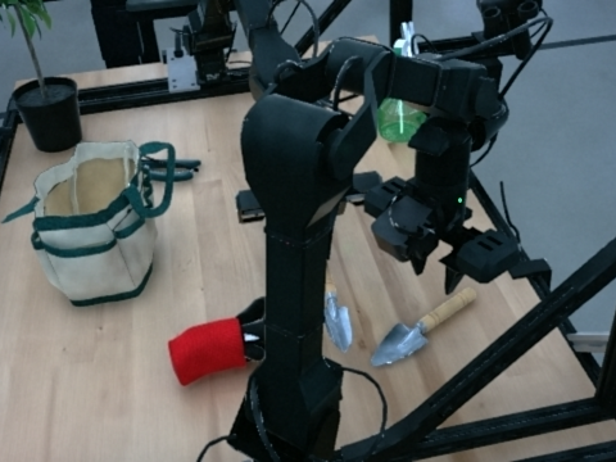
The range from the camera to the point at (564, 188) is 2679 millimetres.
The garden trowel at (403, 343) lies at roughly 918 millimetres from the camera.
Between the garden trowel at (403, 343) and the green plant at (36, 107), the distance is 735 millimetres.
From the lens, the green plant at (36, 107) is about 1258 millimetres away.
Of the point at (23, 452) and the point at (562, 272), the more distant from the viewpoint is the point at (562, 272).
